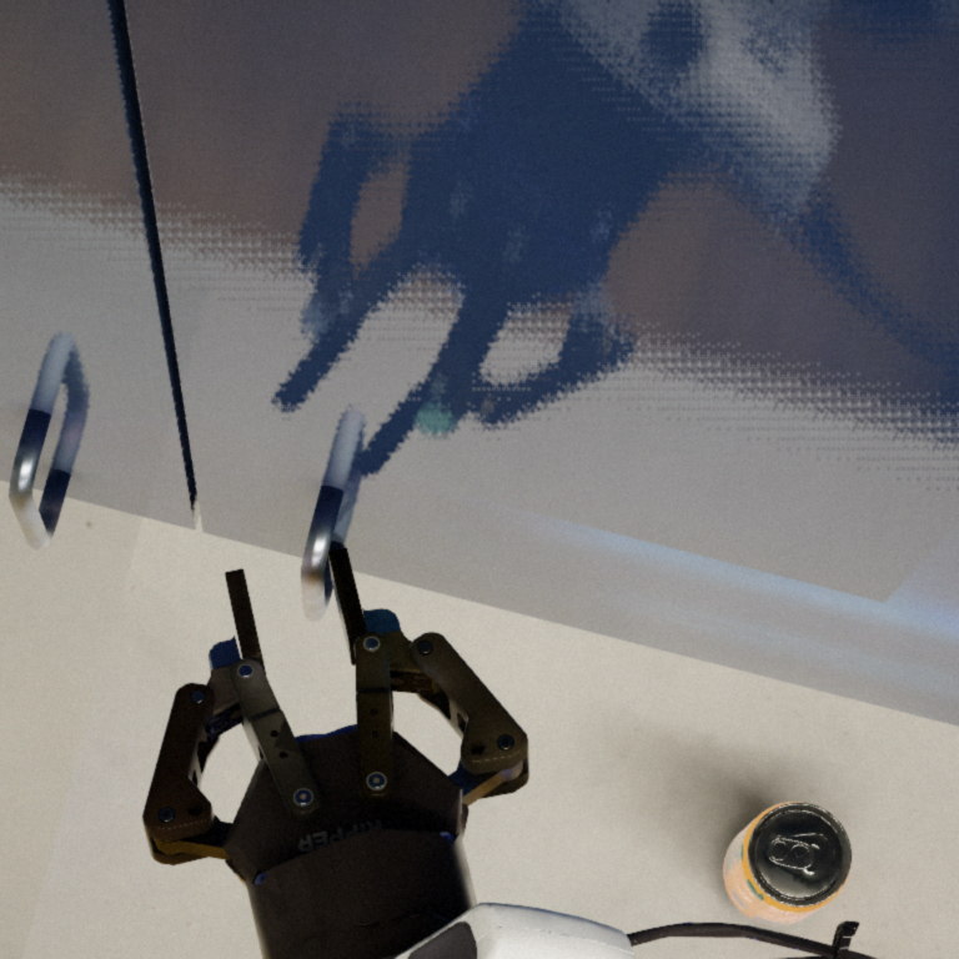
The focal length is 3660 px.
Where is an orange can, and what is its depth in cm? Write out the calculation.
Position in the image: (792, 880)
Edge pixels: (748, 824), (827, 904)
Apparent size = √((827 - 748)² + (904 - 824)²) = 112 px
True size ≈ 5.8 cm
Depth = focal length · true size / apparent size = 3660 · 5.8 / 112 = 189.5 cm
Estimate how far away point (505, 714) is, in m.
1.27
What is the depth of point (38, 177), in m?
0.98
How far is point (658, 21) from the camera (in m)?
0.74
